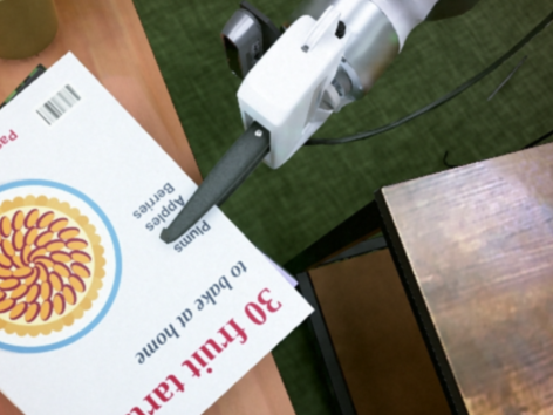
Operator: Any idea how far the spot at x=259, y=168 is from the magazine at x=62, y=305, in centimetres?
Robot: 65.3 cm
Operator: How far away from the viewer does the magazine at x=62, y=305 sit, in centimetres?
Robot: 38.4 cm
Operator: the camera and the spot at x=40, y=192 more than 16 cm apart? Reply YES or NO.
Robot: YES
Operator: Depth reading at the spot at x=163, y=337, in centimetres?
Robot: 38.4 cm
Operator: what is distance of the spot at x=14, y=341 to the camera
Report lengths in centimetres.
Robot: 38.2 cm
